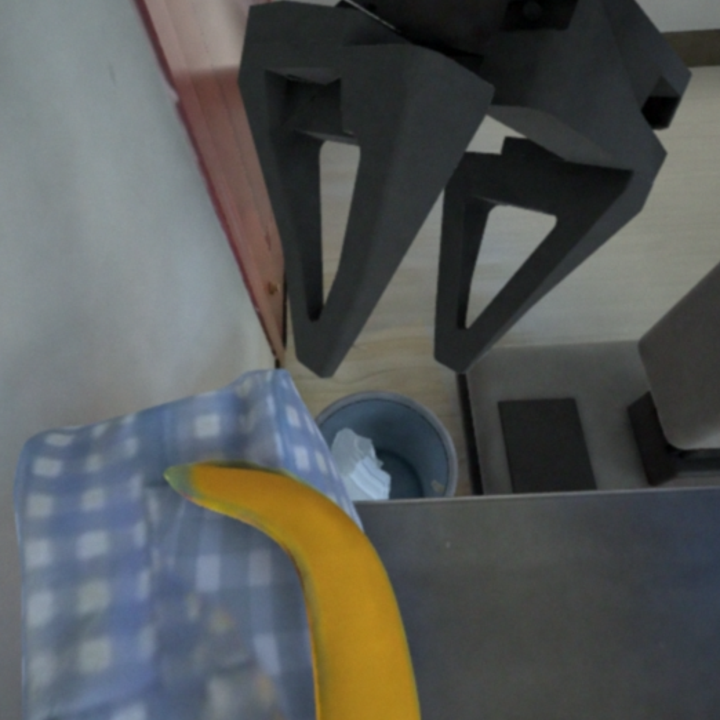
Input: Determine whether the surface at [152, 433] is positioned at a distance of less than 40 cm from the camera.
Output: yep
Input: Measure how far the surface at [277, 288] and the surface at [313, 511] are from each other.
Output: 97.7 cm
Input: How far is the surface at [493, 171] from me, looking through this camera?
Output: 17.0 cm
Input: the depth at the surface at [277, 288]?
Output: 110.7 cm
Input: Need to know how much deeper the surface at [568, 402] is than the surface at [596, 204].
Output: 79.7 cm
